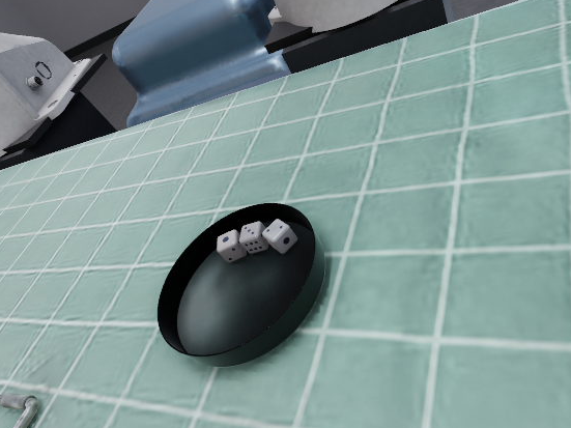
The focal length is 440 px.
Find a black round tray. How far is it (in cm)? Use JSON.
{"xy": [225, 324], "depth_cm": 19.9}
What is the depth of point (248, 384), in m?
0.177
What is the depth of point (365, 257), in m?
0.194
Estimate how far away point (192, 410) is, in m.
0.181
